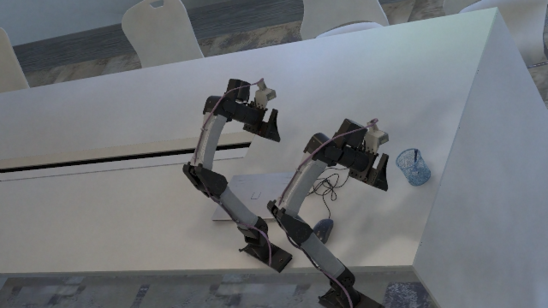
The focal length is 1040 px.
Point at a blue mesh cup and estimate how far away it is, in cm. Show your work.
Pixel: (423, 171)
Endpoints: (403, 151), (424, 183)
Size in the image = √((424 − 403)² + (183 − 151)²) = 38 px
Physical size ≈ 12.7 cm
Depth = focal length × physical size / size in the image = 1040 × 12.7 / 38 = 347.6 cm
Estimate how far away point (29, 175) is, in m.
4.82
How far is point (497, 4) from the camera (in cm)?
452.8
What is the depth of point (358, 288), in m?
4.78
